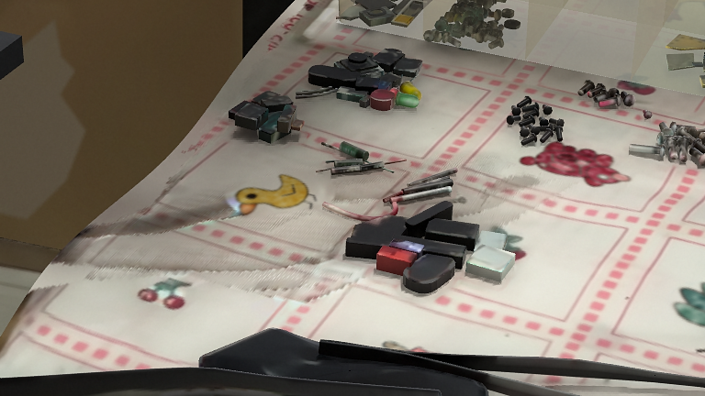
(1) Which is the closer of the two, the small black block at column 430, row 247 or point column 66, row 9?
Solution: The small black block at column 430, row 247.
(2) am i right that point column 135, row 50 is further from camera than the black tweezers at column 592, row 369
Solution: Yes.
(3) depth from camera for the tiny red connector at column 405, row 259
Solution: 21.6 inches.
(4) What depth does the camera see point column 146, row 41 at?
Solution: 69.6 inches.
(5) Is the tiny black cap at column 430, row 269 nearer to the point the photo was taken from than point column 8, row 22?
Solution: Yes.
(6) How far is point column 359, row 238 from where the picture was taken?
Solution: 22.1 inches.
